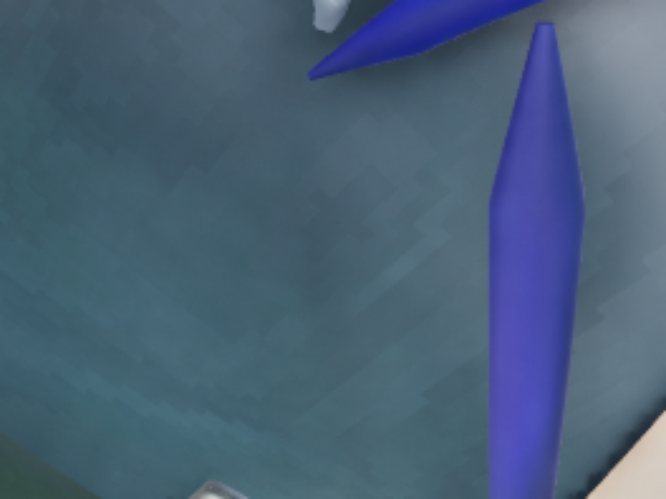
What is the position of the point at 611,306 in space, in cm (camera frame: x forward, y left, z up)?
(10.8, -4.9, -0.9)

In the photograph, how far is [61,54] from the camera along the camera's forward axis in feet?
0.34

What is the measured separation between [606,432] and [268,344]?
73 millimetres

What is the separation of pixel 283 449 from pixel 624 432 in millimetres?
77

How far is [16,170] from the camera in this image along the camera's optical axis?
0.12 metres

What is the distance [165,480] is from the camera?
0.16 m

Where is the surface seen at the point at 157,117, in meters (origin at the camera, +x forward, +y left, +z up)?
(0.106, 0.030, 0.022)

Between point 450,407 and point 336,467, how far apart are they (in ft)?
0.11

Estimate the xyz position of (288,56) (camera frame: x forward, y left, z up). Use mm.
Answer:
(97, 7, 29)

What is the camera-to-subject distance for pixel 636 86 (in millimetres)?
87

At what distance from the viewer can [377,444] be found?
0.14 m

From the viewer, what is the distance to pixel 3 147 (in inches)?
4.53

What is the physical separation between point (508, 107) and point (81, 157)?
0.07 metres

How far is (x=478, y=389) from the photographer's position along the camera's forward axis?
0.409 feet

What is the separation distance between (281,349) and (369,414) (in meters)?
0.02

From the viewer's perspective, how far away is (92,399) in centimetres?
14.9

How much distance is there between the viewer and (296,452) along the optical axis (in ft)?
0.48
